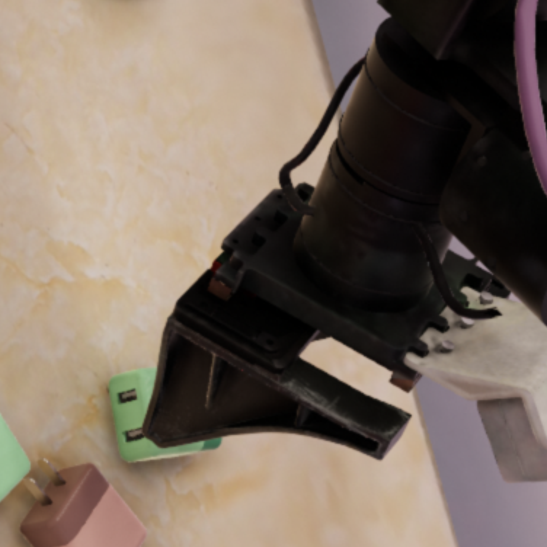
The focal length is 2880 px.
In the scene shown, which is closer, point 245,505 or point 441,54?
point 441,54

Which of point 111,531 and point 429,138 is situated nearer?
point 429,138

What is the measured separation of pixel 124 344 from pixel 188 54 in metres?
0.162

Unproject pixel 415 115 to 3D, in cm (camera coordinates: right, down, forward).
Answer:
(5.2, -5.8, 105.9)

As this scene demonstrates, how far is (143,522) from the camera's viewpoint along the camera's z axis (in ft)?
4.381

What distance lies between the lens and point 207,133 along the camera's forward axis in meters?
1.422

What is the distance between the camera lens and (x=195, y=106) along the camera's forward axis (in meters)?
1.420

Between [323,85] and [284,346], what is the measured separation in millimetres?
400

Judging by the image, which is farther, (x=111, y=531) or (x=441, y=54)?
(x=111, y=531)

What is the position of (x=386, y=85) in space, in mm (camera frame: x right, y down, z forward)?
(42, -69, 1061)

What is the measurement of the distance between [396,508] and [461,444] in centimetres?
10.0

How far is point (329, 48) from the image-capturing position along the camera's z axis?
1565mm

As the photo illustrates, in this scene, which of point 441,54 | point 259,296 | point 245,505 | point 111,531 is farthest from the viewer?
point 245,505

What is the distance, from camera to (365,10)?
5.065ft

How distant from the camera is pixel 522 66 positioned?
3.207 feet

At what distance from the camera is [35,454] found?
129.5cm

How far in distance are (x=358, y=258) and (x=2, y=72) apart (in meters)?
0.290

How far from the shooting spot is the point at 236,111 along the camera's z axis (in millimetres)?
1441

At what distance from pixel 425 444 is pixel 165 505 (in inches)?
7.77

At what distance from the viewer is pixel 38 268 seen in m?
1.320

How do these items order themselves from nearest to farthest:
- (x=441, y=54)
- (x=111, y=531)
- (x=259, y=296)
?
(x=441, y=54)
(x=259, y=296)
(x=111, y=531)

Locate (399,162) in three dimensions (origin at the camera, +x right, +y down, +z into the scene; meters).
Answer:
(0.047, -0.041, 1.072)

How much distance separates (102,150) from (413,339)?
30.0 cm
